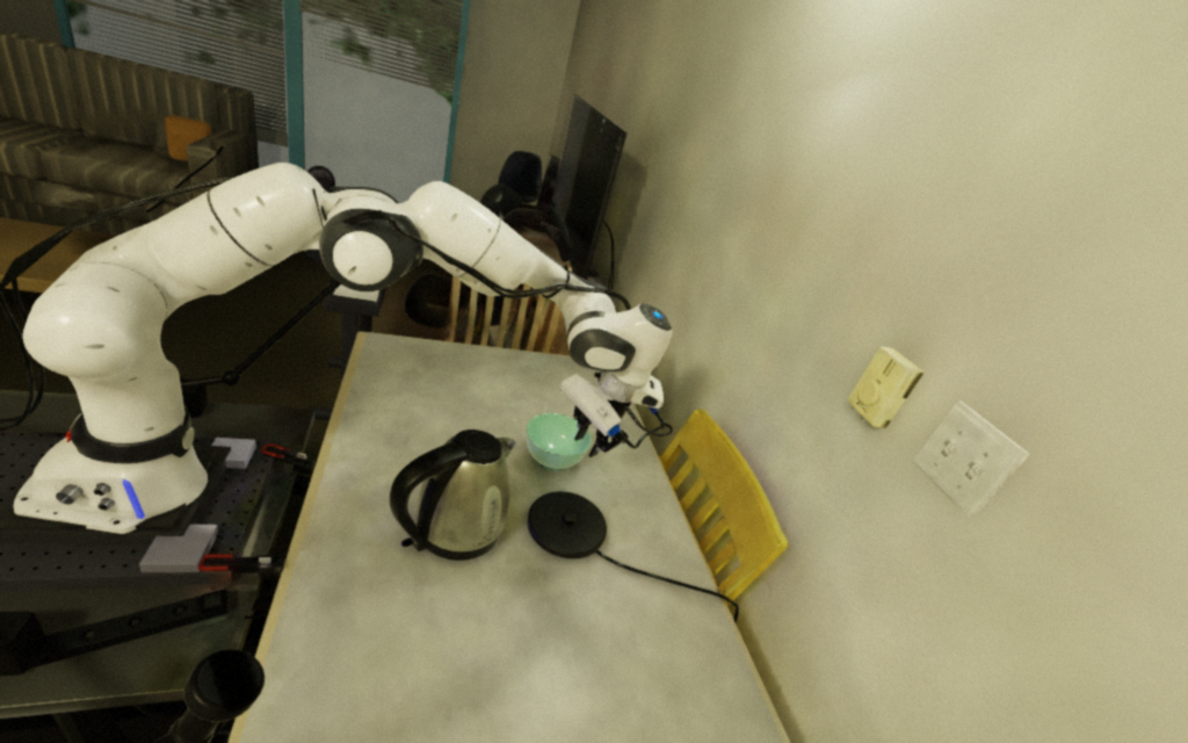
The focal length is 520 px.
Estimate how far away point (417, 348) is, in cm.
143.4
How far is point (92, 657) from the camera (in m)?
0.672
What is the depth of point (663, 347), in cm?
90.6
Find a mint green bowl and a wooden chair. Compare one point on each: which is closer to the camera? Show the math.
Mint green bowl: pixel (559, 435), depth ≈ 123.5 cm
Wooden chair: pixel (752, 513), depth ≈ 104.4 cm
Depths: 104.4 < 123.5
Answer: wooden chair
